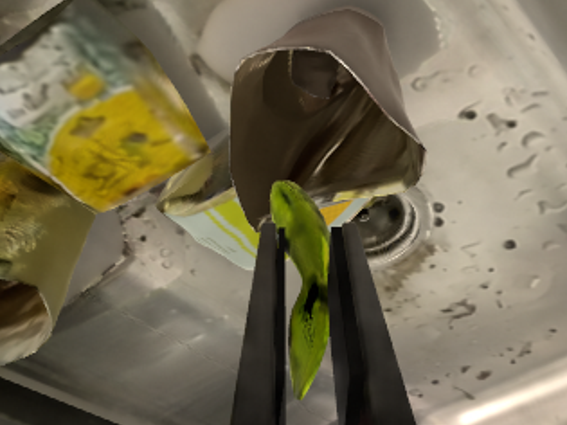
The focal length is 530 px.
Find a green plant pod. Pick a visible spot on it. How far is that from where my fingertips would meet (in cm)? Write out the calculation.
Where the fingertips would meet: pixel (307, 265), depth ≈ 15.3 cm
Green plant pod: pixel (312, 258), depth ≈ 15.6 cm
Ahead = object depth - fingertip depth = 15.6 - 15.3 = 0.3 cm
Right of the fingertips ≈ 0.1 cm
Down from the fingertips ≈ -0.2 cm
Straight-line distance = sqrt(ahead^2 + right^2 + down^2) = sqrt(0.3^2 + 0.1^2 + (-0.2)^2) = 0.4 cm
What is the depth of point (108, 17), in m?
0.240
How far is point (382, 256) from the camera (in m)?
0.391
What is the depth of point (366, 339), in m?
0.109
